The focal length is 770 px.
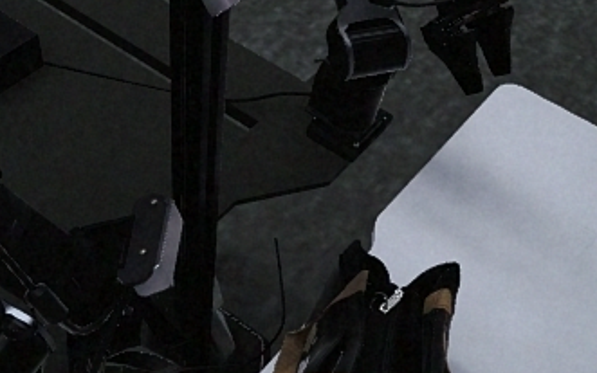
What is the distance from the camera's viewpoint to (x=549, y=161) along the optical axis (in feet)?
3.880

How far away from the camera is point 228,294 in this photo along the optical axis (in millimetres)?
1831

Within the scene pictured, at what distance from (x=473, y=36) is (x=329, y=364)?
14.89 inches

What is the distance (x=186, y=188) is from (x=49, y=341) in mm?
251

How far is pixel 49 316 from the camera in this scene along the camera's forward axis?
44.5 centimetres

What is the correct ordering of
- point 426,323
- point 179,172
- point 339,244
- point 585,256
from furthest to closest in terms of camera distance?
point 339,244 > point 585,256 > point 179,172 > point 426,323

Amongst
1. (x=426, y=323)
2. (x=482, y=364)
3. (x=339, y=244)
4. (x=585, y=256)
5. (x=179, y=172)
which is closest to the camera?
(x=426, y=323)

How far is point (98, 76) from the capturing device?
118.5 cm

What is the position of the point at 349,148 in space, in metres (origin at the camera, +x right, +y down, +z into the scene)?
(0.072, -0.054, 1.112)

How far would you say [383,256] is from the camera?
3.376 feet

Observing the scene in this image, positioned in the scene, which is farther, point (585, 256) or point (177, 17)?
point (585, 256)

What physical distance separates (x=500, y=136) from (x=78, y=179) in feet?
2.083

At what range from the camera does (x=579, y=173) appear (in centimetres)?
117.3

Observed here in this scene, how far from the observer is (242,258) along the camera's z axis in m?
1.904

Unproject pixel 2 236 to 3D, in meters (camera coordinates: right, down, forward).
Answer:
(-0.189, 0.032, 0.484)

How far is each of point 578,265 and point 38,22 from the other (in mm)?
904

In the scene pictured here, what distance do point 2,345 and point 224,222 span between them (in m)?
1.309

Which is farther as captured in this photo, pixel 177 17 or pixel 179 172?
pixel 179 172

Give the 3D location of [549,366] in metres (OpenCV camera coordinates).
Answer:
(0.307, 0.221, 0.950)

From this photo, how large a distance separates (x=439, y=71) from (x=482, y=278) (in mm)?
1521

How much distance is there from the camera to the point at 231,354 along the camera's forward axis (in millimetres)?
1564

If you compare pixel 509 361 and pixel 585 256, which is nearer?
pixel 509 361

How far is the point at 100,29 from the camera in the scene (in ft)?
4.186
